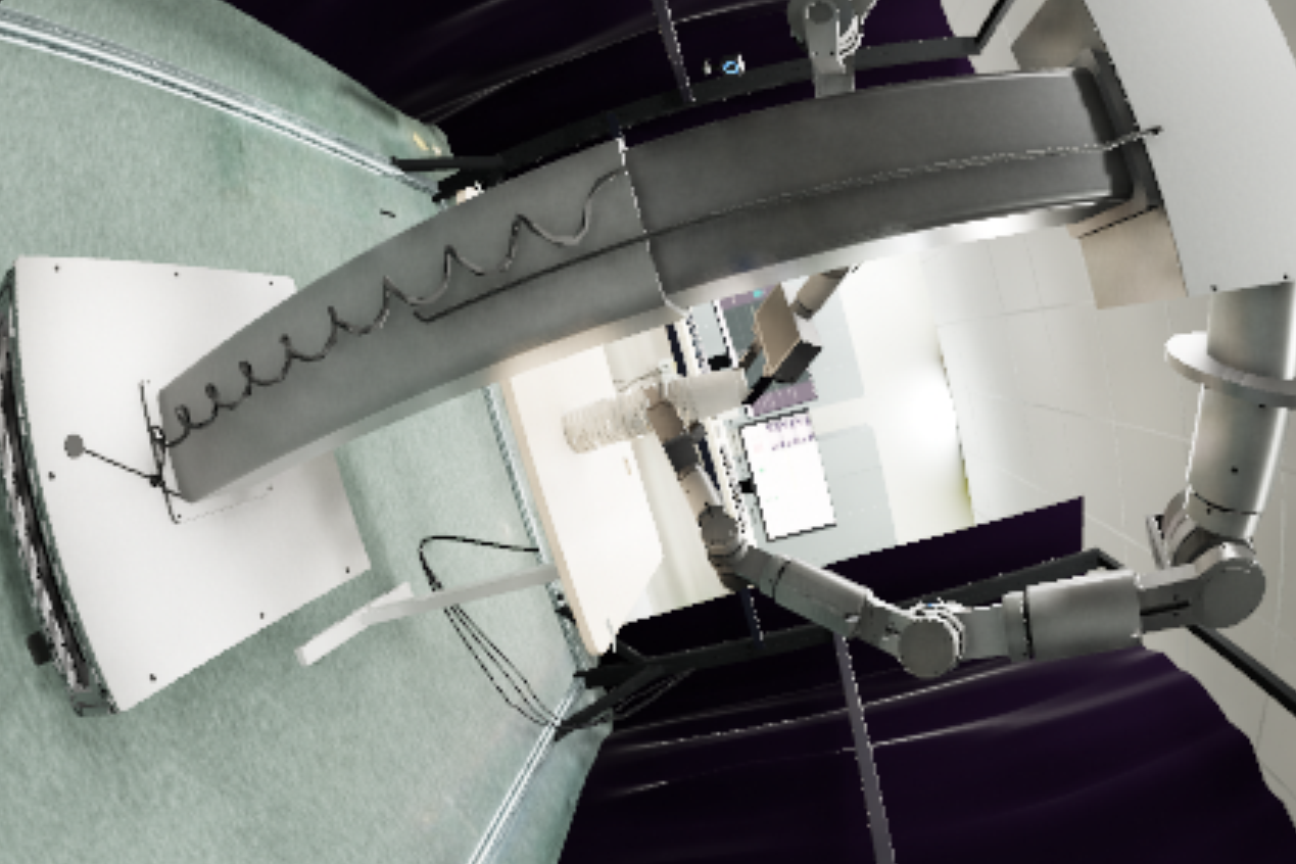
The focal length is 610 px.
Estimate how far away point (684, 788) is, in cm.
185.2
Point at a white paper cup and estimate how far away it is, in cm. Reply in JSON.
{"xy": [724, 384], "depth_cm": 100.2}
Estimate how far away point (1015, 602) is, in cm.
68.3
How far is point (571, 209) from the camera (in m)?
0.431
